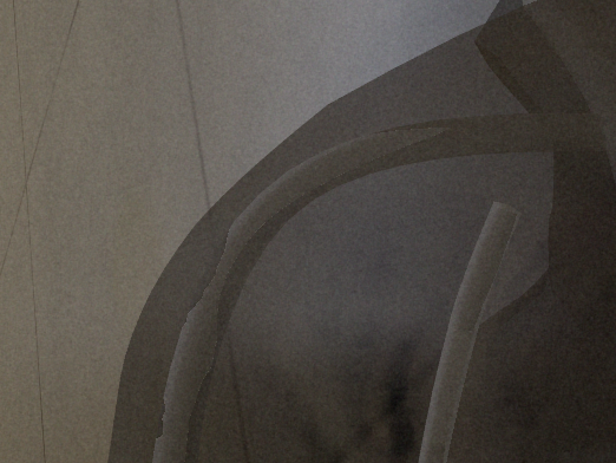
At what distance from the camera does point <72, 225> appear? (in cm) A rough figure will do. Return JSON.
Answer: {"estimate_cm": 56}
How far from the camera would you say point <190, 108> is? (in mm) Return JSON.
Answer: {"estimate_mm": 390}
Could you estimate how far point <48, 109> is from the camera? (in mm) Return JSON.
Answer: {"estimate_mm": 624}
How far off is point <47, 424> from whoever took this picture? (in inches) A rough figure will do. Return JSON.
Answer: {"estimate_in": 24}
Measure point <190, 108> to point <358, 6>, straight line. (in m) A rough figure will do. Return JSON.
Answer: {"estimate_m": 0.13}
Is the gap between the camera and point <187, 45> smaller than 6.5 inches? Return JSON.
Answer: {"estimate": false}
